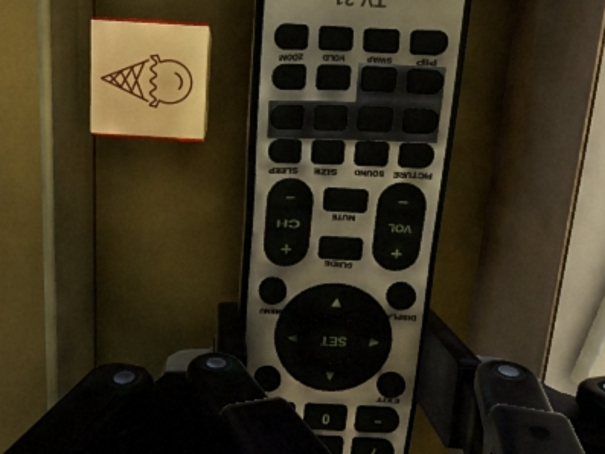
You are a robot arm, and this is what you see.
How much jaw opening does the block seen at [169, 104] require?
2.8 cm
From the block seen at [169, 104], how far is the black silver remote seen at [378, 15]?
5.2 cm
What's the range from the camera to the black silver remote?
13.1 cm
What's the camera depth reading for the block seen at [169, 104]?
13.7 cm
